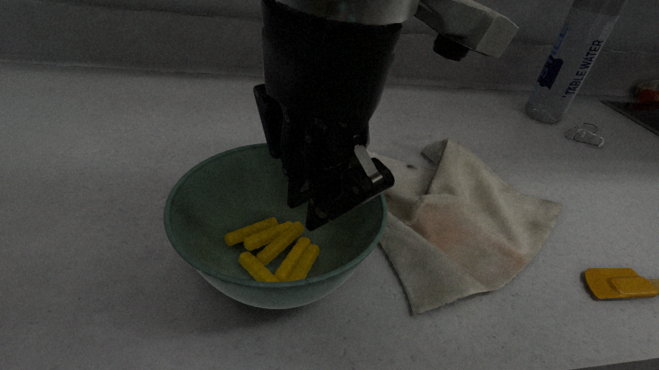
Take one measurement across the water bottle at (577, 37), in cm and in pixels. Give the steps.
Actual size ≈ 7.5 cm
Endpoints: (560, 29), (601, 49)
Apparent size = √((601 − 560)² + (49 − 29)²) = 46 px
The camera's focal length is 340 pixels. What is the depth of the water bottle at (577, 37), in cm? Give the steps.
Distance from the camera = focal length × actual size / apparent size = 340 × 7.5 / 46 = 55.4 cm
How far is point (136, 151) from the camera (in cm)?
43.5
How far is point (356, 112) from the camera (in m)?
0.19
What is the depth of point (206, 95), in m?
0.58
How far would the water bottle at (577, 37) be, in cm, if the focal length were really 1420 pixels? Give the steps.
Distance from the camera = focal length × actual size / apparent size = 1420 × 7.5 / 46 = 231.5 cm
